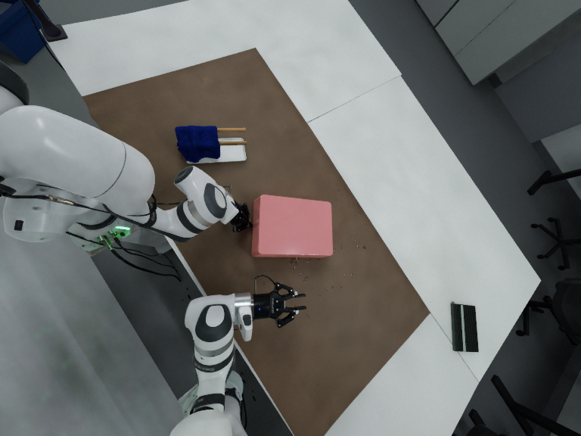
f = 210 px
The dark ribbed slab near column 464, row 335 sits 103.8cm from the camera.
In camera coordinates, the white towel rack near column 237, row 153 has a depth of 91.7cm.
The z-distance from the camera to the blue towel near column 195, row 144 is 76.6cm.
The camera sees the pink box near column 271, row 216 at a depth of 78.6cm.
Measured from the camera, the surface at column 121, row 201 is 36.7cm away.
